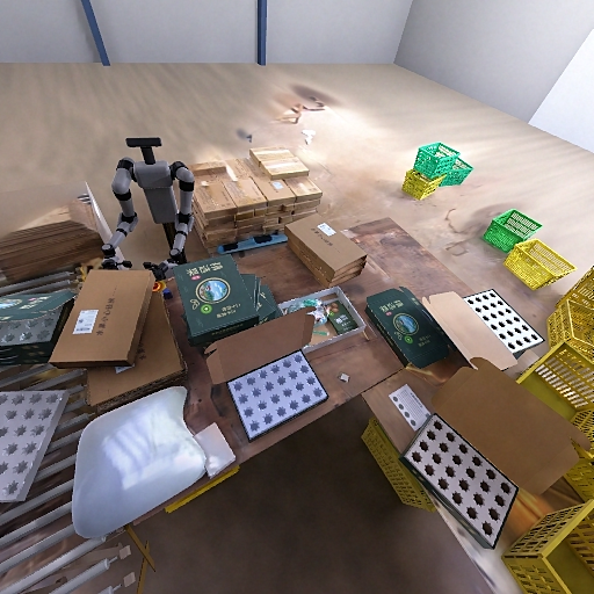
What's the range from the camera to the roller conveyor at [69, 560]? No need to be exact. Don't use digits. One hundred two centimetres.
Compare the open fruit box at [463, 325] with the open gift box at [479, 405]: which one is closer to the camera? The open gift box.
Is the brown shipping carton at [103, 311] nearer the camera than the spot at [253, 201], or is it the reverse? The brown shipping carton at [103, 311].
